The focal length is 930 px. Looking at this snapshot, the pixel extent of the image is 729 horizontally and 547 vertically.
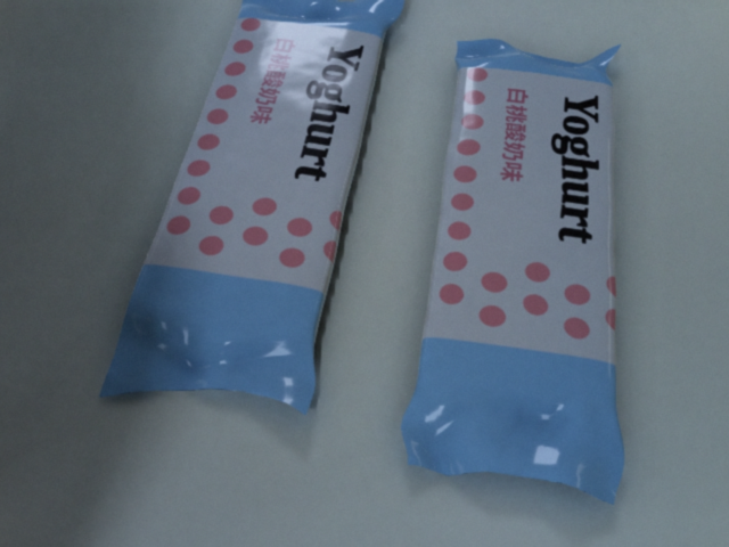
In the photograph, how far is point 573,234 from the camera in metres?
0.233

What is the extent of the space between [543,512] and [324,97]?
0.418 ft

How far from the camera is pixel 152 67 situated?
27.7cm

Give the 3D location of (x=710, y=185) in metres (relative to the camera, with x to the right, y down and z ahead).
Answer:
(0.095, -0.024, 0.256)

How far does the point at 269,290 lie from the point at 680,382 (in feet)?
0.328

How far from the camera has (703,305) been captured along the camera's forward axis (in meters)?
0.232

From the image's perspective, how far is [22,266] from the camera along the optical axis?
0.234 metres

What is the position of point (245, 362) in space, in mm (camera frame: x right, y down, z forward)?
(-28, 21, 215)

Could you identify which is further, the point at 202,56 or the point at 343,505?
the point at 202,56

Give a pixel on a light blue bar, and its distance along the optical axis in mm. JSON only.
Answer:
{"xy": [215, 233], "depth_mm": 231}

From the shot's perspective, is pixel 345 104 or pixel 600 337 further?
pixel 345 104

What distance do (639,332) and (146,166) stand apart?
13.7 cm

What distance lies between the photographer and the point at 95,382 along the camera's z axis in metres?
0.215

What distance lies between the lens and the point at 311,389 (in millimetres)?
211

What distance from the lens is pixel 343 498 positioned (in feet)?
0.657

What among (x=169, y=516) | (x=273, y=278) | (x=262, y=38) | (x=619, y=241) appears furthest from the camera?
(x=262, y=38)

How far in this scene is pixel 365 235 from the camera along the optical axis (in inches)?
9.55

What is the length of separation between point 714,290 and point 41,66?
0.657 ft
